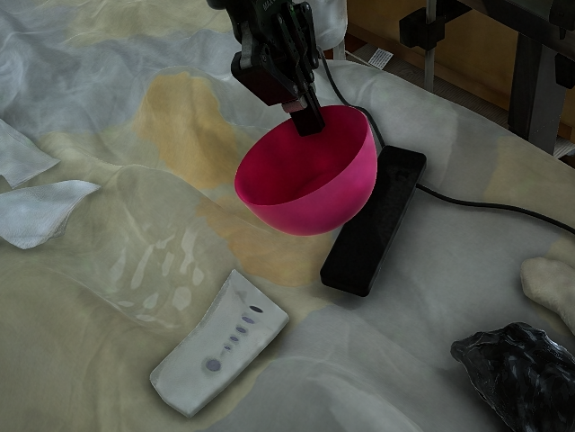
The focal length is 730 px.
### From the black power brick at x=382, y=214, how far is the white remote control at x=223, y=326?
Measured point to point, the black power brick at x=382, y=214 and the white remote control at x=223, y=326 are 178 mm apart.

### Is the spot at pixel x=331, y=362 or is the pink bowl at x=322, y=170 the farther one from the camera?
Between the spot at pixel x=331, y=362 and the pink bowl at x=322, y=170, the more distant from the lens is the pink bowl at x=322, y=170.

### Please report the distance between the lens and the white remote control at x=223, y=326.
The camera is separated from the white remote control at x=223, y=326 by 595 mm.

